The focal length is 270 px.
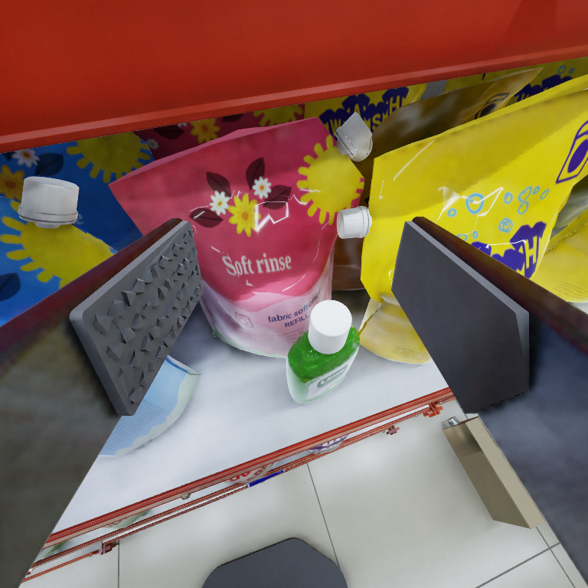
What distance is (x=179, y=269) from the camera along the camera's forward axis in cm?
7.4

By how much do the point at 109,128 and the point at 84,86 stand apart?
1.2 centimetres

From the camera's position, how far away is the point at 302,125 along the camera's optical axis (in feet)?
0.613

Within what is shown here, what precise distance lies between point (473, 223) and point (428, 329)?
19.3 cm

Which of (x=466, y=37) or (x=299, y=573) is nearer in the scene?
(x=466, y=37)

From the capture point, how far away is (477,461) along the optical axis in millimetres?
820

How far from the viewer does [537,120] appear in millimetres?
176

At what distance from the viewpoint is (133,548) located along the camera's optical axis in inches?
31.32

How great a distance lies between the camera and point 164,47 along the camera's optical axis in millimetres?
86

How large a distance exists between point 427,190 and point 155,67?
0.186m

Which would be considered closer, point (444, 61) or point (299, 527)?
point (444, 61)

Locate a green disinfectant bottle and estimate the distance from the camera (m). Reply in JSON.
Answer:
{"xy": [325, 368], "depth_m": 0.226}

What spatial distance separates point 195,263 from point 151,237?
0.069 ft

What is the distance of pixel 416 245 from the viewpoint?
7.4 centimetres

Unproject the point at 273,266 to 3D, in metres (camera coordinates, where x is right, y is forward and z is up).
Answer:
(-0.017, 0.232, 0.023)

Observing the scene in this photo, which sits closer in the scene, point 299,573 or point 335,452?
point 299,573

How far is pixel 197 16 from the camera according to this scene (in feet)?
0.271

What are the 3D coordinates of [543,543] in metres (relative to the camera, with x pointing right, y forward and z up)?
(0.726, 0.794, -0.726)
